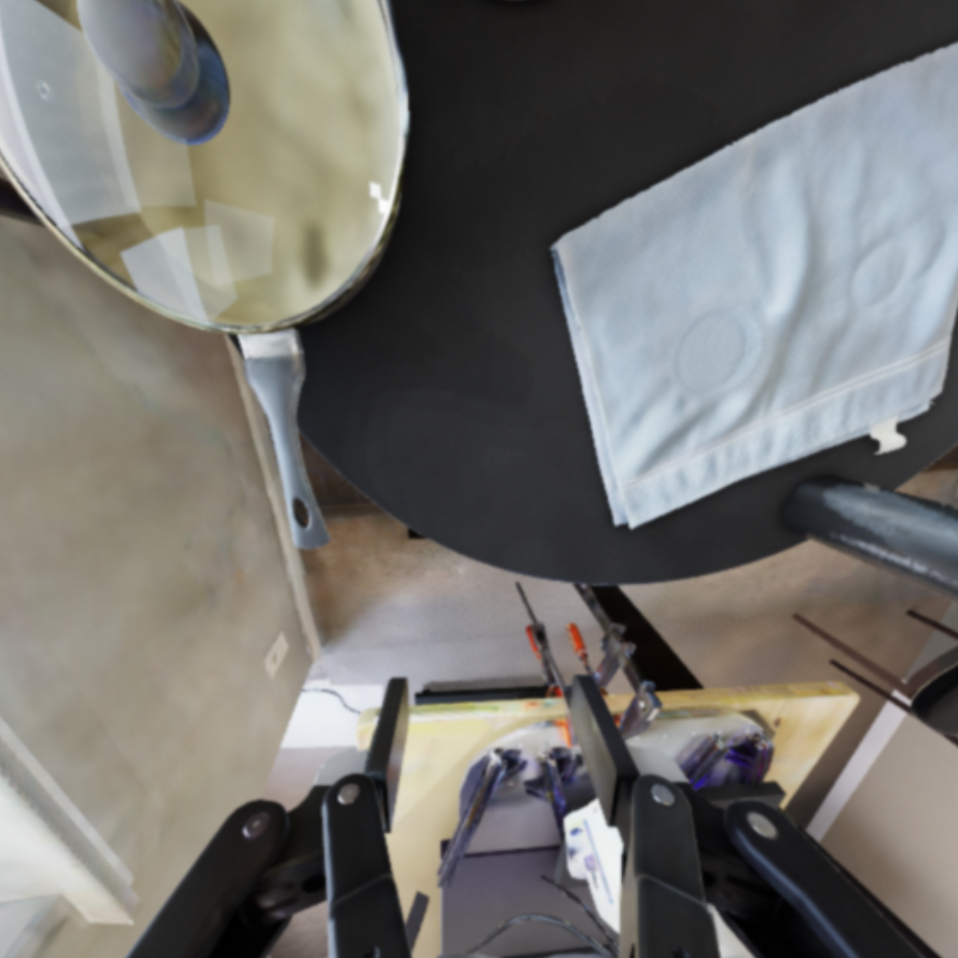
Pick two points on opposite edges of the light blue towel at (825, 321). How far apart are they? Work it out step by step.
True size ≈ 35.1 cm
Edges: (767, 125), (860, 435)
Size in the image = √((860 − 767)² + (435 − 125)²) = 324 px
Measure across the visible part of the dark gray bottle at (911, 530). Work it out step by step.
True size ≈ 8.6 cm
Edges: (892, 575), (925, 498)
Size in the image = √((925 − 892)² + (575 − 498)²) = 84 px
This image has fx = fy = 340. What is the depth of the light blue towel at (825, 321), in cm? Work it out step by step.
Distance from the camera = focal length × true size ÷ size in the image = 340 × 35.1 ÷ 324 = 36.8 cm
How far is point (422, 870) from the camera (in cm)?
58.8
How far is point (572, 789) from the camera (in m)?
0.494
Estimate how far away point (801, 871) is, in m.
0.066
